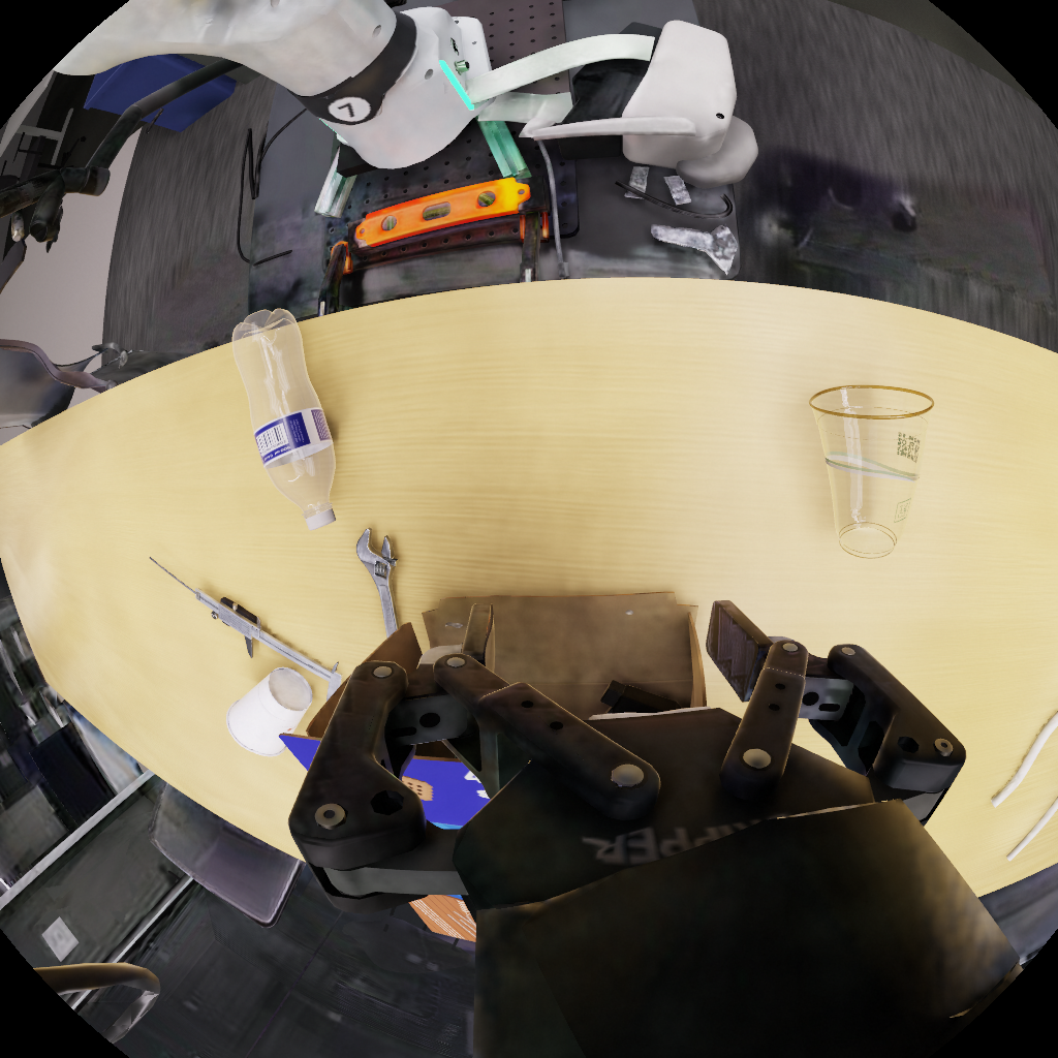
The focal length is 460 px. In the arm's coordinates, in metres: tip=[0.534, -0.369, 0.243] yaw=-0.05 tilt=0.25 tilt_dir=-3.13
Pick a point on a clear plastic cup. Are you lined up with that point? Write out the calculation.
Clear plastic cup: pixel (883, 433)
Going straight down, the gripper lands at: (620, 505)
Error right in the image ≈ 0.161 m
Error up in the image ≈ 0.077 m
Image right, in the arm's axes = (cos(yaw), sin(yaw)) = (cos(-0.05), sin(-0.05)) = (0.999, -0.050)
Image up, in the arm's axes = (-sin(yaw), cos(yaw)) = (0.050, 0.999)
Move = error right · image right + error up · image up = 0.161 · (0.999, -0.050) + 0.077 · (0.050, 0.999) = (0.165, 0.069) m
Goal = tip + move = (0.534, -0.369) + (0.165, 0.069) = (0.699, -0.300) m
Distance to move = √(0.165² + 0.069²) = 0.179 m
Lined up (within 0.02 m)? 0.179 ≥ 0.02, so no
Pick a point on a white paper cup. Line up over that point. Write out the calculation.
White paper cup: pixel (290, 688)
Going straight down, the gripper lands at: (620, 505)
Error right in the image ≈ -0.348 m
Error up in the image ≈ -0.234 m
Image right, in the arm's axes = (cos(yaw), sin(yaw)) = (cos(-0.05), sin(-0.05)) = (0.999, -0.050)
Image up, in the arm's axes = (-sin(yaw), cos(yaw)) = (0.050, 0.999)
Move = error right · image right + error up · image up = -0.348 · (0.999, -0.050) + (-0.234) · (0.050, 0.999) = (-0.359, -0.216) m
Goal = tip + move = (0.534, -0.369) + (-0.359, -0.216) = (0.175, -0.585) m
Distance to move = √((-0.359)² + (-0.216)²) = 0.419 m
Lined up before the move (within 0.02 m)? 0.419 ≥ 0.02, so no
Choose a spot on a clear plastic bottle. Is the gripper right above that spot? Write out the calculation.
Clear plastic bottle: pixel (270, 393)
Going straight down, the gripper lands at: (620, 505)
Error right in the image ≈ -0.276 m
Error up in the image ≈ 0.092 m
Image right, in the arm's axes = (cos(yaw), sin(yaw)) = (cos(-0.05), sin(-0.05)) = (0.999, -0.050)
Image up, in the arm's axes = (-sin(yaw), cos(yaw)) = (0.050, 0.999)
Move = error right · image right + error up · image up = -0.276 · (0.999, -0.050) + 0.092 · (0.050, 0.999) = (-0.271, 0.106) m
Goal = tip + move = (0.534, -0.369) + (-0.271, 0.106) = (0.263, -0.263) m
Distance to move = √((-0.271)² + 0.106²) = 0.291 m
Lined up (within 0.02 m)? 0.291 ≥ 0.02, so no
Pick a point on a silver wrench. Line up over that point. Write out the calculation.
Silver wrench: pixel (369, 556)
Going straight down, the gripper lands at: (620, 505)
Error right in the image ≈ -0.217 m
Error up in the image ≈ -0.059 m
Image right, in the arm's axes = (cos(yaw), sin(yaw)) = (cos(-0.05), sin(-0.05)) = (0.999, -0.050)
Image up, in the arm's axes = (-sin(yaw), cos(yaw)) = (0.050, 0.999)
Move = error right · image right + error up · image up = -0.217 · (0.999, -0.050) + (-0.059) · (0.050, 0.999) = (-0.220, -0.048) m
Goal = tip + move = (0.534, -0.369) + (-0.220, -0.048) = (0.314, -0.417) m
Distance to move = √((-0.220)² + (-0.048)²) = 0.225 m
Lined up before the move (within 0.02 m)? 0.225 ≥ 0.02, so no
